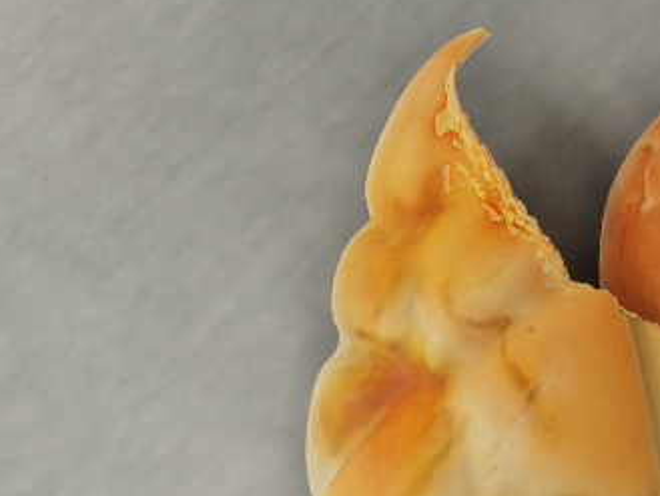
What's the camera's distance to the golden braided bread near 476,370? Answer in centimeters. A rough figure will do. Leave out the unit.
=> 20
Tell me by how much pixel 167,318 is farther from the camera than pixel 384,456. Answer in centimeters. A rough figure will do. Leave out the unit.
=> 6
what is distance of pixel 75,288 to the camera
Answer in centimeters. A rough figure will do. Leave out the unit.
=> 26
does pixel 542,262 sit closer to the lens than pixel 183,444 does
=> Yes
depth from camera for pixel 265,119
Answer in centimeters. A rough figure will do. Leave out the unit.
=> 26
